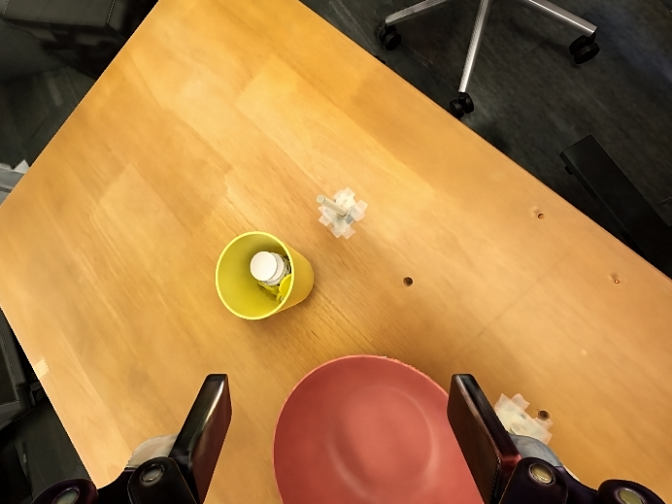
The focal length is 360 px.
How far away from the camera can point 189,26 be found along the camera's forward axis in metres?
0.47

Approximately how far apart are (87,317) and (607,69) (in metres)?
1.34

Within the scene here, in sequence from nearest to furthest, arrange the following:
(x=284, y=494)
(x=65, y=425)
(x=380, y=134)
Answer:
(x=284, y=494)
(x=380, y=134)
(x=65, y=425)

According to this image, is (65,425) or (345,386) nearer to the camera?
(345,386)

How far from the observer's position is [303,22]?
0.42m

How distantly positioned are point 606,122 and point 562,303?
0.95 metres

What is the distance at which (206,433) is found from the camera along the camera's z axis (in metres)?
0.11

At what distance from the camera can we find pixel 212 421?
115 mm

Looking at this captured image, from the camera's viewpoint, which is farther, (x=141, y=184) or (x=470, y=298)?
(x=141, y=184)

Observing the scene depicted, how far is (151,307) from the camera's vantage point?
438 millimetres

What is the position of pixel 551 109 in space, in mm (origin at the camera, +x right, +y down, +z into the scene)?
(612, -407, 1036)

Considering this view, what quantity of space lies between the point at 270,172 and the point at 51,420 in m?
1.67

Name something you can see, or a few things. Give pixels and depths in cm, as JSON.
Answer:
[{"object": "white disc", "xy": [266, 271], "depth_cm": 34.3}, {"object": "yellow cup", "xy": [238, 261], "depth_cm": 34.4}]

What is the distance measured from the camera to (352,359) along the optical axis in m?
0.32

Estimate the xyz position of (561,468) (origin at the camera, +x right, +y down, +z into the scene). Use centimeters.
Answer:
(6.3, 6.0, 10.2)

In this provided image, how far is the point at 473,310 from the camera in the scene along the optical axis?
33.7 centimetres

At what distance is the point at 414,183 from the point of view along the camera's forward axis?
36.6cm

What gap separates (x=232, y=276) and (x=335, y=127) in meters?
0.20
